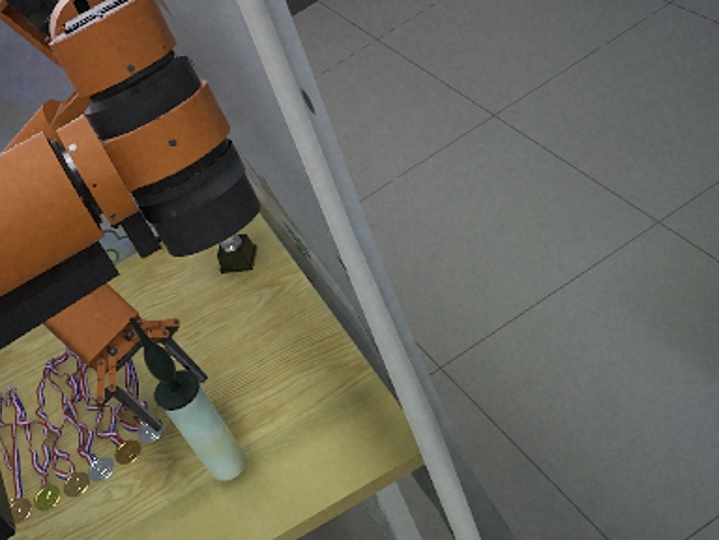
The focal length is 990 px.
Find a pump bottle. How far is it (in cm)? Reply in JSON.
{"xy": [208, 428], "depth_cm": 115.5}
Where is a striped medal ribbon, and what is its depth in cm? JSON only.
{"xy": [100, 417], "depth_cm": 137.4}
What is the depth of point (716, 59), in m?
2.520
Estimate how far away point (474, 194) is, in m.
2.493
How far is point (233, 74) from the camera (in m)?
0.721
